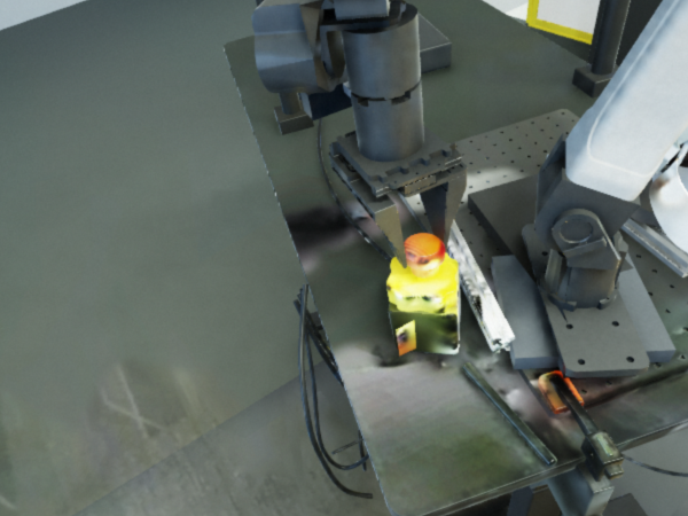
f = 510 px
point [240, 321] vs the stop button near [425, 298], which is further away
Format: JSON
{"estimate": "point [240, 321]"}
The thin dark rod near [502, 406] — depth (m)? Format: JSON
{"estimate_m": 0.465}
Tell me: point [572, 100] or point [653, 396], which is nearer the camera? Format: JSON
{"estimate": "point [653, 396]"}
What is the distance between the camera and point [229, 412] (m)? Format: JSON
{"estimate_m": 1.650}
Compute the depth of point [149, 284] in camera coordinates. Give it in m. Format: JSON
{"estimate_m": 2.174}
